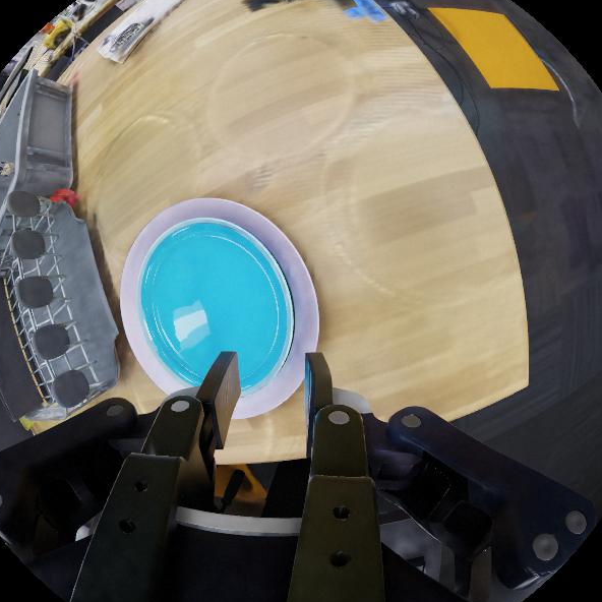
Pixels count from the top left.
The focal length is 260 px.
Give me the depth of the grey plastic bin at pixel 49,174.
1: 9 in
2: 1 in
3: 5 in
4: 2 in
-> 1: 9 in
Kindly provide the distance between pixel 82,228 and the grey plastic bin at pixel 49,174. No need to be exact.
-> 5 in.
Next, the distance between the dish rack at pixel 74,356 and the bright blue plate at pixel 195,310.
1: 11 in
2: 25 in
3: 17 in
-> 1: 11 in
